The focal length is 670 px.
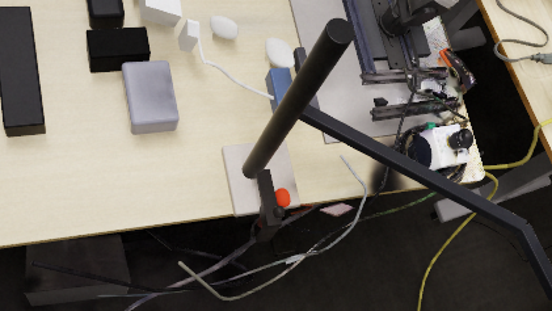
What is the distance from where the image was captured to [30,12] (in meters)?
1.182

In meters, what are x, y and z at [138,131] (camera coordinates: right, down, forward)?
(-0.233, -0.041, 1.181)

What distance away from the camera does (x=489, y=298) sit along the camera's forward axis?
2.176 meters

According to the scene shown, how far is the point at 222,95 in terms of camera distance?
1.265m

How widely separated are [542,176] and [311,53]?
1.330 meters

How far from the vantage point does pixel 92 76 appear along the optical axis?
121.9cm

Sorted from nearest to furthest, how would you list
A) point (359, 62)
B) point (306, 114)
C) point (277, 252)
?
point (306, 114) < point (359, 62) < point (277, 252)

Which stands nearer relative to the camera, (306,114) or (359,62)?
(306,114)

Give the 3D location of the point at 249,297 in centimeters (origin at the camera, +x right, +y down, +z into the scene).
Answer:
(-7.4, 41.6, 199.3)

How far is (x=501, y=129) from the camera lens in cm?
242.4

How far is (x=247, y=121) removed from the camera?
1.258 metres

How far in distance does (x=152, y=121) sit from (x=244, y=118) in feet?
0.589

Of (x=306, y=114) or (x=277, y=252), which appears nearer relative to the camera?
(x=306, y=114)

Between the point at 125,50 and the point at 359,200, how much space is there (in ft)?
3.882

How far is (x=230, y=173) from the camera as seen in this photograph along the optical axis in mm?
1195

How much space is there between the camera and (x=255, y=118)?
1264 millimetres

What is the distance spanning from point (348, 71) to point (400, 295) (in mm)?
1016
